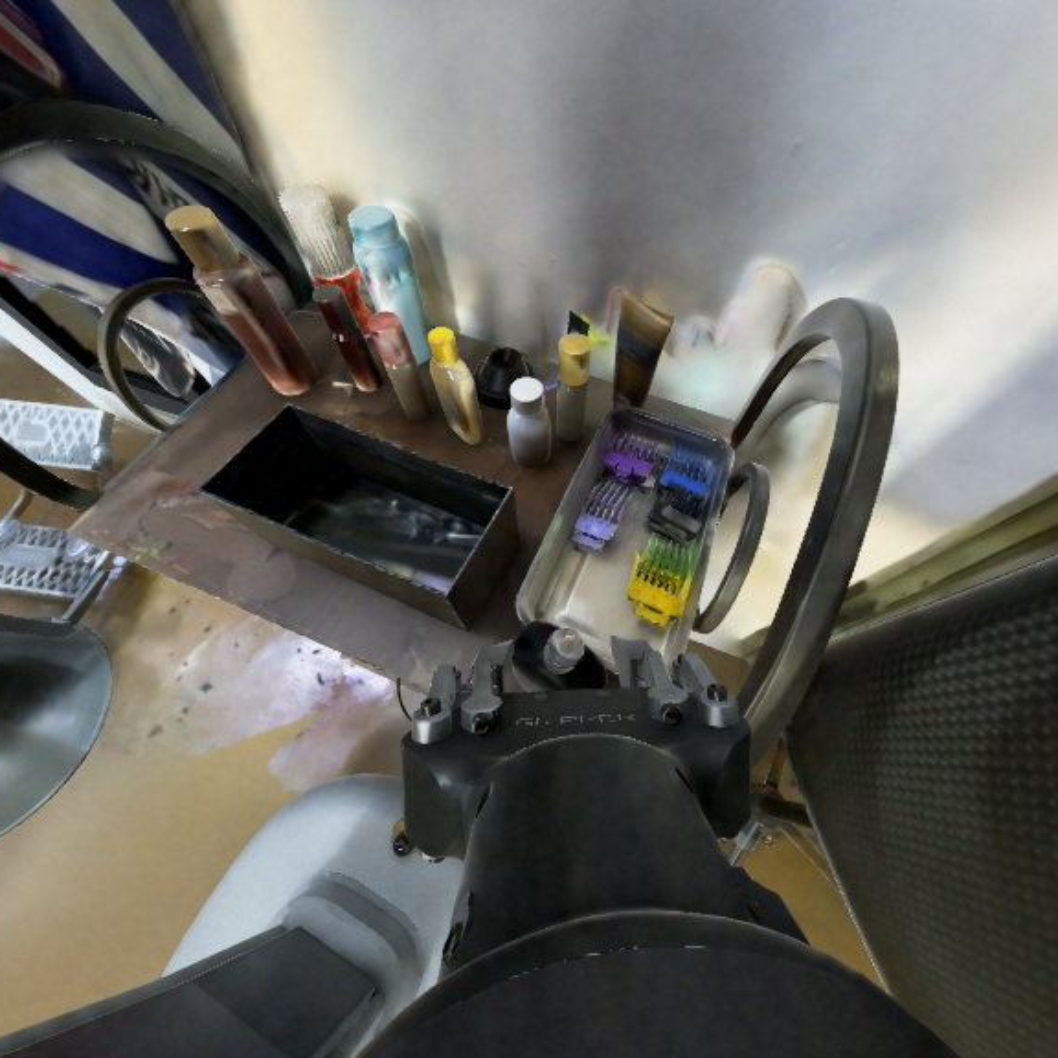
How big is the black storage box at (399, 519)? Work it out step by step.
Actual span ~ 24.5 cm
Endpoints: (242, 448), (505, 567)
Span in pixels = sqrt((505 - 242)**2 + (567 - 448)**2) = 289 px
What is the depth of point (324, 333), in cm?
55.4
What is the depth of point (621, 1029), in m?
0.03
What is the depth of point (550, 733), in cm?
10.9
